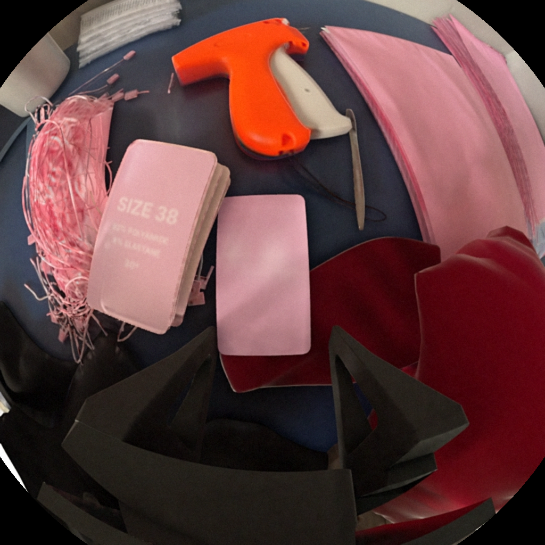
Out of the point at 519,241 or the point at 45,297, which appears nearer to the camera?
the point at 519,241

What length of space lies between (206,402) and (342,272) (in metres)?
0.096

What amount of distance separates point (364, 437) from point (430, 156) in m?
0.184

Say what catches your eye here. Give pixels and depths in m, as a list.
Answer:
- pink bag [453, 184]: 0.129 m

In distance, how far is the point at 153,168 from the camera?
0.088 metres

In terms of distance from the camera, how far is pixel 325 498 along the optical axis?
27mm

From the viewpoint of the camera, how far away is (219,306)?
114 mm

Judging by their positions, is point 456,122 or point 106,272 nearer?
point 106,272

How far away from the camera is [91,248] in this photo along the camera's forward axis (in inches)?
3.92

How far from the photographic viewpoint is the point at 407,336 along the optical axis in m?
0.123

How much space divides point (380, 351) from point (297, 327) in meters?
0.061

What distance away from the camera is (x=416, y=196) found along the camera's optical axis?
131mm

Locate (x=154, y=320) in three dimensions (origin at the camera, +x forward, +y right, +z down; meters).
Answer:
(0.092, -0.054, 0.022)

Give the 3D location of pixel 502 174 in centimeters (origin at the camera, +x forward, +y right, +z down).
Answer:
(14.2, 25.6, -10.9)

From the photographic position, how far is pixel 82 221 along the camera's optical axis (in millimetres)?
95

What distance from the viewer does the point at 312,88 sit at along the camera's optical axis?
108 millimetres

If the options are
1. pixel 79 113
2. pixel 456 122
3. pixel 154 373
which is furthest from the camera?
pixel 456 122

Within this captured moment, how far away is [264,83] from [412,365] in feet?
0.702
